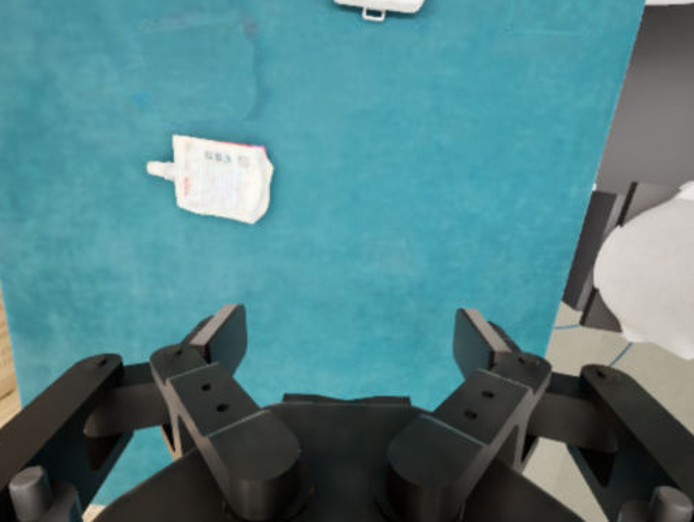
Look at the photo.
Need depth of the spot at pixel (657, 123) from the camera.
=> 872 millimeters
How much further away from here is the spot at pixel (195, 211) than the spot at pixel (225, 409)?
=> 340 millimeters
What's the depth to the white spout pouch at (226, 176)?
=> 388 millimeters
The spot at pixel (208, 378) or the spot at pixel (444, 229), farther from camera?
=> the spot at pixel (444, 229)
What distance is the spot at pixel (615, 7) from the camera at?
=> 353 millimeters
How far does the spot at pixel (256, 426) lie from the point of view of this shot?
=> 65 millimeters
